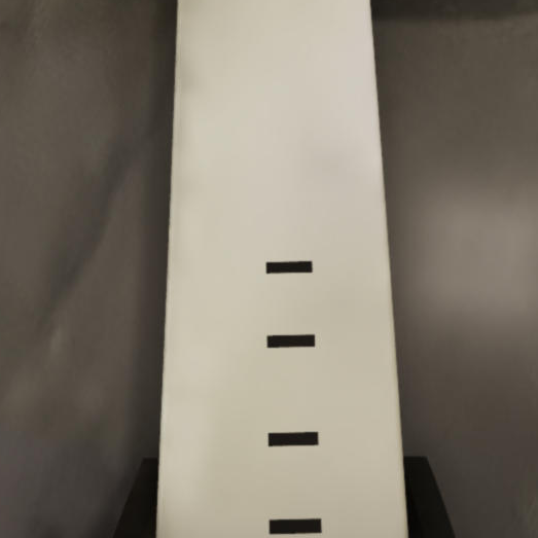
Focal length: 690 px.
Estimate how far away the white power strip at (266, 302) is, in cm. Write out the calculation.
Real size ≈ 3.8 cm
Edge pixels: (165, 302), (391, 302)
Size in pixels = 391 − 165 = 226 px
Depth = focal length × real size ÷ size in pixels = 690 × 3.8 ÷ 226 = 11.6 cm
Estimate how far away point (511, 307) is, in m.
0.161
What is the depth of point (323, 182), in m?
0.125
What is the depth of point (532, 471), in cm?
15.2
